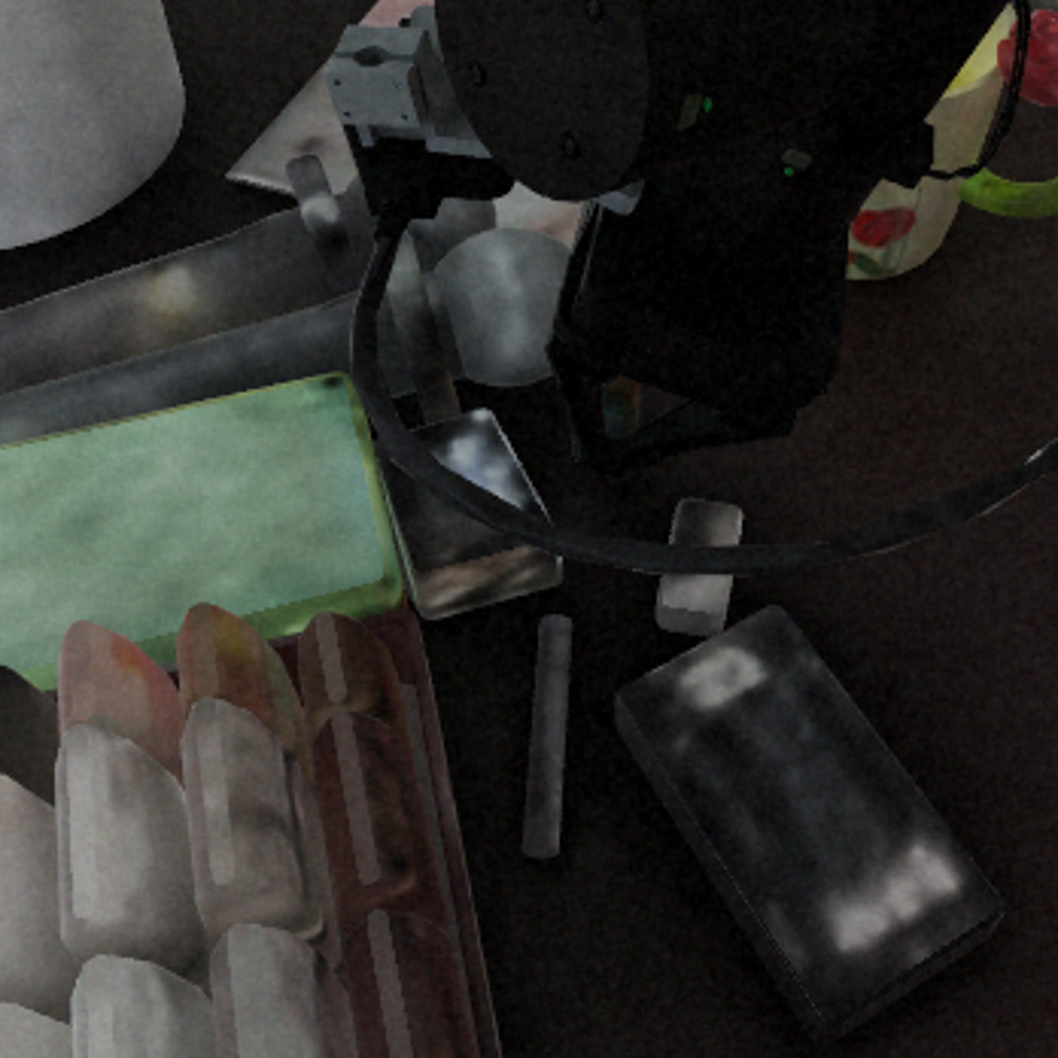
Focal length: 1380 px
<question>Please check if the black flat case's width goes beyond 3.6 centimetres. True or false?</question>
<answer>true</answer>
<question>Give an estimate of the overall length of the black flat case. In centimetres, please. Number only.</question>
<answer>11</answer>
<question>If I'm looking through this camera, how far away is the black flat case? In centimetres, please. Number only.</question>
<answer>36</answer>
